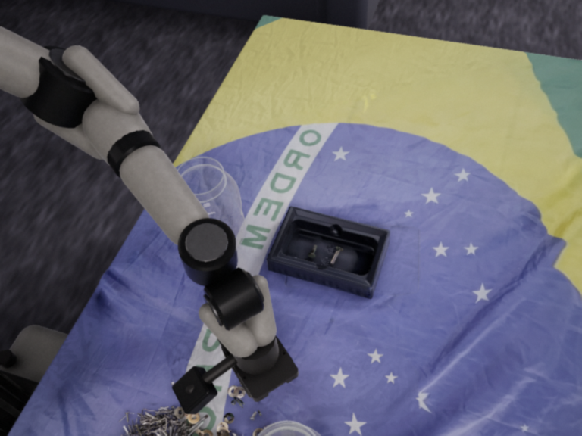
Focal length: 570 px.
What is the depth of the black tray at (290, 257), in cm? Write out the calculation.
Actual size ≈ 17.6 cm
Opposite edges: (276, 235), (382, 265)
Size in the image = √((382 − 276)² + (265 − 235)²) = 110 px
Depth = focal length × actual size / size in the image = 570 × 17.6 / 110 = 91.2 cm
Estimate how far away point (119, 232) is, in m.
1.915
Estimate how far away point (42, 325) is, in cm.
172.9
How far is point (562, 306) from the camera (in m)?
0.858
